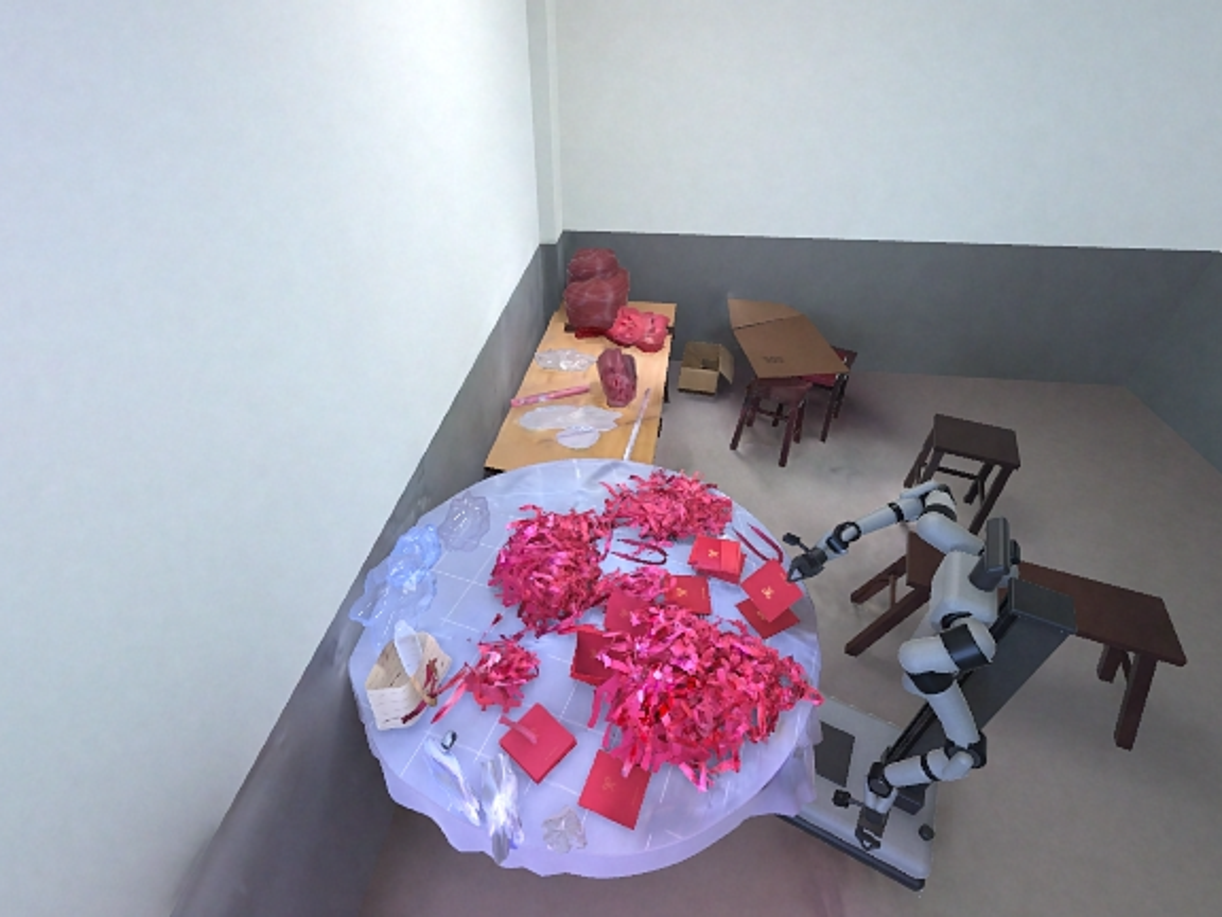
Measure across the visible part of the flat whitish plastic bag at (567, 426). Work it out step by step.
True size ≈ 51.8 cm
Opposite edges: (521, 426), (617, 426)
Apparent size = 617 - 521 = 96 px
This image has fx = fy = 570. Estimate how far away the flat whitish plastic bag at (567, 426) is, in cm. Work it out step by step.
Depth = focal length · true size / apparent size = 570 · 51.8 / 96 = 307.6 cm
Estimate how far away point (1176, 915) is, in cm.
185.0
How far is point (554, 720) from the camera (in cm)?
150.6
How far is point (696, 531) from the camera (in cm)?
201.6
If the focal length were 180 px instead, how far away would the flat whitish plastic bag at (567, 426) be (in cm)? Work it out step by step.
Depth = focal length · true size / apparent size = 180 · 51.8 / 96 = 97.1 cm
